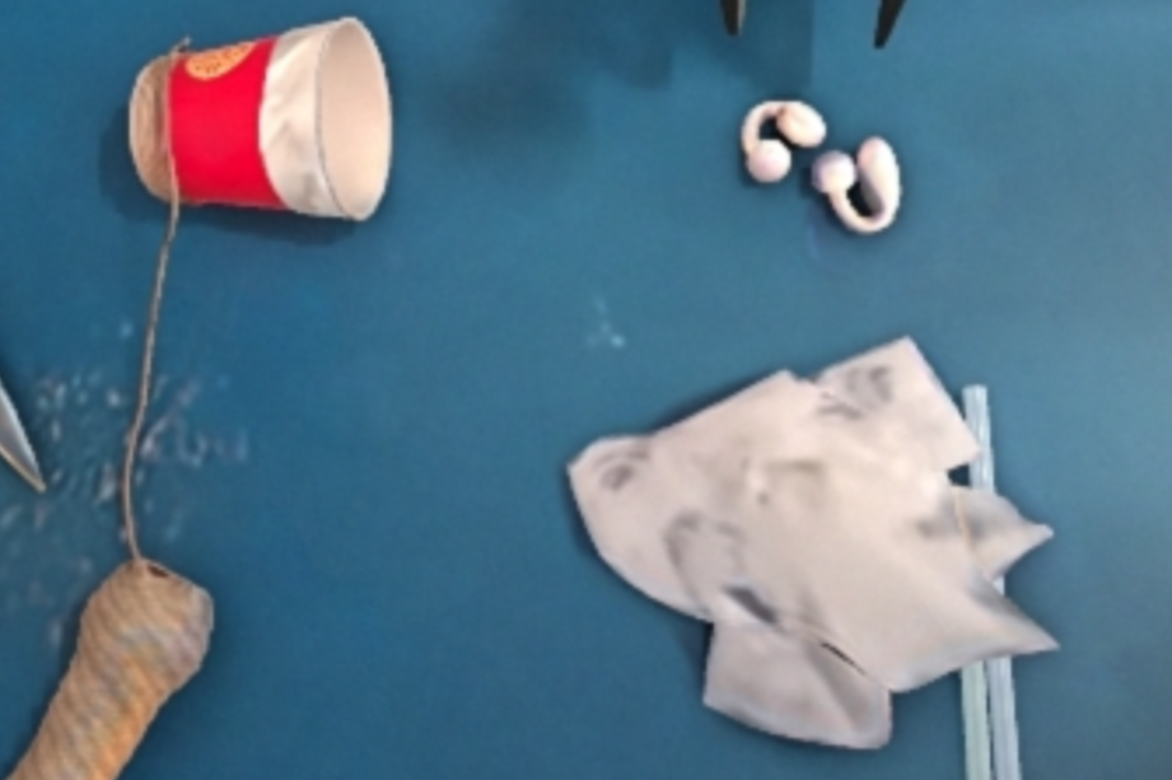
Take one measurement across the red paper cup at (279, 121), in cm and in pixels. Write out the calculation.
Physical span ≈ 6.3 cm
Edge pixels: (279, 34), (279, 208)
Span in pixels = 208 - 34 = 174 px
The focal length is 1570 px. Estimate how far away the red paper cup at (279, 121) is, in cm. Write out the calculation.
Depth = focal length × physical span / span in pixels = 1570 × 6.3 / 174 = 56.8 cm
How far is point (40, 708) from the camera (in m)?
0.578
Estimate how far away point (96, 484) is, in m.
0.596
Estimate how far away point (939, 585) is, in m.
0.497
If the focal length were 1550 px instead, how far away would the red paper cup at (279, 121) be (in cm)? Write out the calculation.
Depth = focal length × physical span / span in pixels = 1550 × 6.3 / 174 = 56.1 cm
